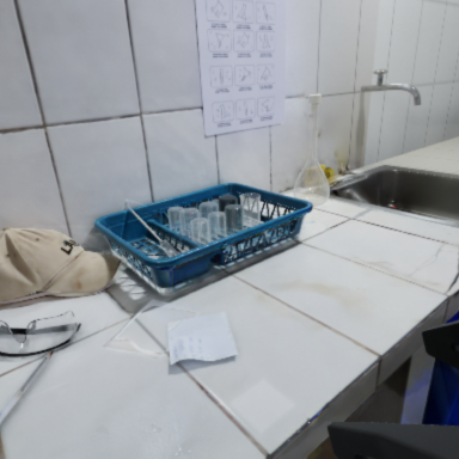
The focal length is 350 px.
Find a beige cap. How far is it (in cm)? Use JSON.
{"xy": [23, 257], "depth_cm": 60.7}
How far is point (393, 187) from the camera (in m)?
1.343
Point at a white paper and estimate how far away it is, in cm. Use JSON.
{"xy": [193, 340], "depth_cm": 50.2}
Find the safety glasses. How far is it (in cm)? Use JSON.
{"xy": [4, 337], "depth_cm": 49.7}
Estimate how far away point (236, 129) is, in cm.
96.0
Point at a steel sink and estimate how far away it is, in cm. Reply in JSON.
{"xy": [414, 195], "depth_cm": 129.7}
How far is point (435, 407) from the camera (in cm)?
75.6
